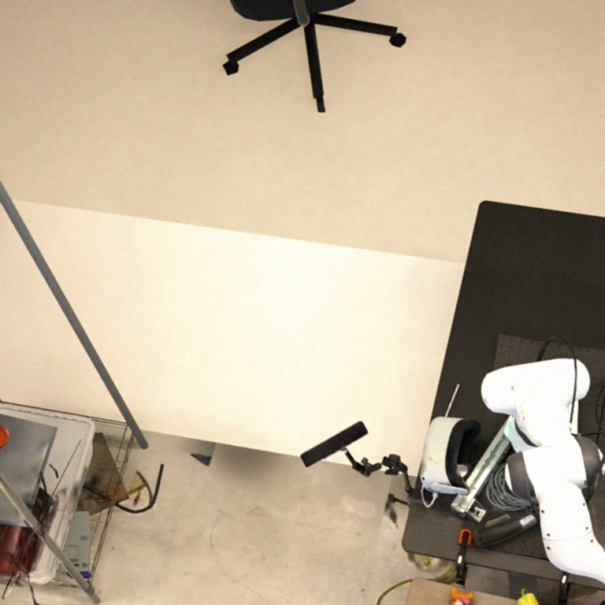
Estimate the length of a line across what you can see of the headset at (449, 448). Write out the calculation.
Real size ≈ 19.6 cm
Endpoints: (441, 493), (456, 418)
Size in pixels = √((456 - 441)² + (493 - 418)²) = 76 px
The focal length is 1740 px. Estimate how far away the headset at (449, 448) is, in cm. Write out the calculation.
Distance from the camera = focal length · real size / size in pixels = 1740 · 19.6 / 76 = 448.7 cm
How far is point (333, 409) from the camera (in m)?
5.473
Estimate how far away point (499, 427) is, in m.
4.540
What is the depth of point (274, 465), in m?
5.414
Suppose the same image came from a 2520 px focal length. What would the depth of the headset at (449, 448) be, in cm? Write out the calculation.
Distance from the camera = focal length · real size / size in pixels = 2520 · 19.6 / 76 = 649.9 cm
